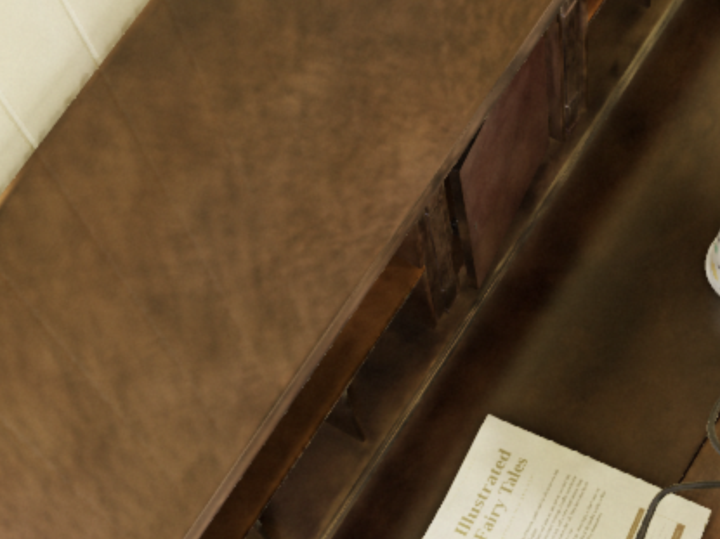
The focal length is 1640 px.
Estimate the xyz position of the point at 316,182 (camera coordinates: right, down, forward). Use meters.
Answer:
(-0.031, -0.062, 1.192)

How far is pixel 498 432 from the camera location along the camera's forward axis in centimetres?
134.2

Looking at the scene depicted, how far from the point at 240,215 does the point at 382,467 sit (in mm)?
288

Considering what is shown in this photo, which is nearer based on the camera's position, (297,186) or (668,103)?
(297,186)

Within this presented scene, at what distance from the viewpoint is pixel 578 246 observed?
142.1 centimetres

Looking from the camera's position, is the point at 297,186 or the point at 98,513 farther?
the point at 297,186

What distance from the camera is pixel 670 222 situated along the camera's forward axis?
1419 millimetres

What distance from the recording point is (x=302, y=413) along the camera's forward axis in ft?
4.100

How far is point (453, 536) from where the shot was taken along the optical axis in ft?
4.282

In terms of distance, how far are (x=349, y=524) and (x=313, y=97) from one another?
1.182ft

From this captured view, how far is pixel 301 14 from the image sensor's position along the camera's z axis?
1.250m

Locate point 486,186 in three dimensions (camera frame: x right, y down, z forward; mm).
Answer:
(100, -66, 1303)

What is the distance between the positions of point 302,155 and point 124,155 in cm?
13.2

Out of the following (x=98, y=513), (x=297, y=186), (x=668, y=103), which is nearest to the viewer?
(x=98, y=513)

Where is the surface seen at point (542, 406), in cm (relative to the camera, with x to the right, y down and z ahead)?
(15.2, 11.5, 136.7)

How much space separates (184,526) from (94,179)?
27.4 centimetres

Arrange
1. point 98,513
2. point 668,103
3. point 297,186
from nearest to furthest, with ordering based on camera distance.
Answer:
1. point 98,513
2. point 297,186
3. point 668,103

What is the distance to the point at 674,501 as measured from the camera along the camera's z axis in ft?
4.257

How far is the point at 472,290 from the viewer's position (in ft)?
4.641

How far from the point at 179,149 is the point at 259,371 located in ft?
0.612

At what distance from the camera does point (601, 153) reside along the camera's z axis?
4.771 feet

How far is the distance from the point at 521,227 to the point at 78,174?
0.407 metres
